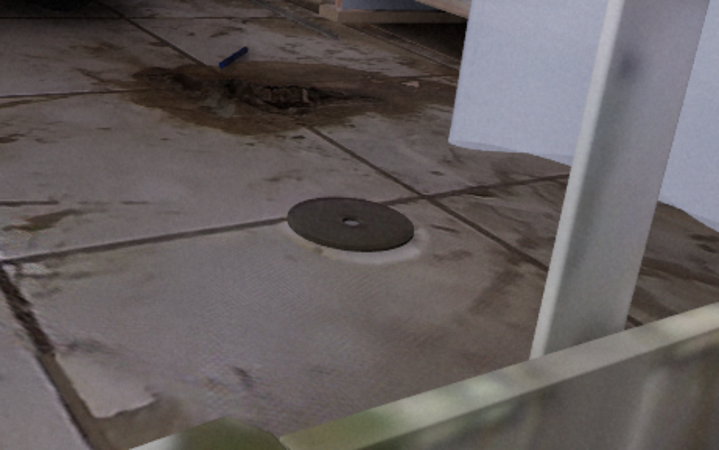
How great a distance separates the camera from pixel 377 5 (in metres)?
1.281

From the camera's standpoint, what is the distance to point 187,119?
75.3cm

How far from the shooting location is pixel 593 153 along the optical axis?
272 millimetres

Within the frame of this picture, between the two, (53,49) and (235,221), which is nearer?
(235,221)

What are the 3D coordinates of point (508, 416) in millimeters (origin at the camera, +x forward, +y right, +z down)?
(277, 46, 59)

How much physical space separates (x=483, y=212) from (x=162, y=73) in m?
0.387

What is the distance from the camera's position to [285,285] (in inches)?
19.64

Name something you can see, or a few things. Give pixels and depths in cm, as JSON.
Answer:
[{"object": "grey round disc", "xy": [319, 218], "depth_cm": 58.4}]

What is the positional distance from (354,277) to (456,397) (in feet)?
0.824

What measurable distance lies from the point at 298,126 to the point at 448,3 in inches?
14.71

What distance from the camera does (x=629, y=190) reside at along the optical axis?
291 mm

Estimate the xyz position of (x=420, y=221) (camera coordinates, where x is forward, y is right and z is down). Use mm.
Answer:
(607, 42, -2)

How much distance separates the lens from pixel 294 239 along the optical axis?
557 mm

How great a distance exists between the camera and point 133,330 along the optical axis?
0.437m

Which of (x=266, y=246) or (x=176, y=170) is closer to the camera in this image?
(x=266, y=246)

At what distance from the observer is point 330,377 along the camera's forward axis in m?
0.420

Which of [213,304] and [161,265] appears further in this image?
[161,265]

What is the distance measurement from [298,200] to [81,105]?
0.250 meters
